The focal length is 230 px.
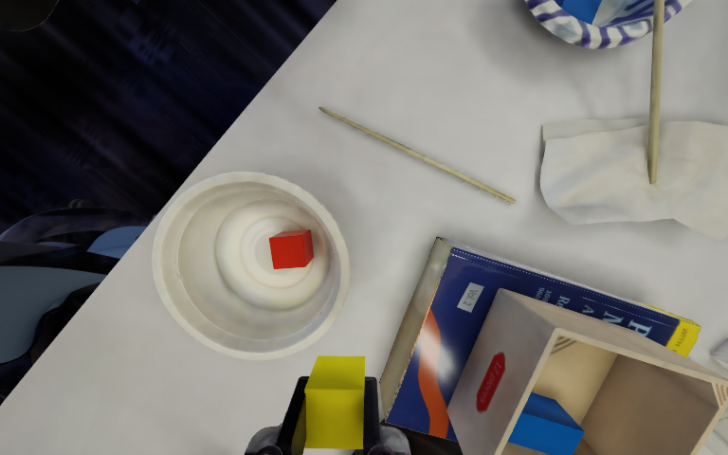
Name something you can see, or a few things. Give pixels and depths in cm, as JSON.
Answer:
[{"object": "blue textbook", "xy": [459, 277], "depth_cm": 20.1}, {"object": "white bowl", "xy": [210, 248], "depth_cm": 21.6}, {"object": "red block", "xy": [300, 252], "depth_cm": 20.3}, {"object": "wooden skewer", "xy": [657, 25], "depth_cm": 17.2}, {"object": "yellow block", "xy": [325, 405], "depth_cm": 11.4}, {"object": "white napkin", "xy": [613, 155], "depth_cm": 21.9}]

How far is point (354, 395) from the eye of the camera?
114 millimetres

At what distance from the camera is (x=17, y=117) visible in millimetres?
919

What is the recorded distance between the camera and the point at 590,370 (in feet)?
0.697

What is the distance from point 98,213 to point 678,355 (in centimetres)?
103.7

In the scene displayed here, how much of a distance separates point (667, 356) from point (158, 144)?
1.368m

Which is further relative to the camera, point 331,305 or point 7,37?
point 7,37

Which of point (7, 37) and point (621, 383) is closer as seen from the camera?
point (621, 383)

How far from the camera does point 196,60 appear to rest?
889 millimetres

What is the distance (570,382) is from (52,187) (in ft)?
5.563

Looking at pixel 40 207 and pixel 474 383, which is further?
pixel 40 207

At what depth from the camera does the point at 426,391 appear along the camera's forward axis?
217 millimetres

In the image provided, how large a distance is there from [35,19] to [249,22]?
108.0cm

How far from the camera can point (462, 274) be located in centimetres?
20.0

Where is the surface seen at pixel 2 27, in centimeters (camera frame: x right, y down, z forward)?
(-14.4, -8.0, 9.2)

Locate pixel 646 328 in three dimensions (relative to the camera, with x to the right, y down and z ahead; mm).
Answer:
(254, 91, 208)

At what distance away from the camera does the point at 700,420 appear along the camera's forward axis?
157mm

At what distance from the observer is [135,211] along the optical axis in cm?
98.2
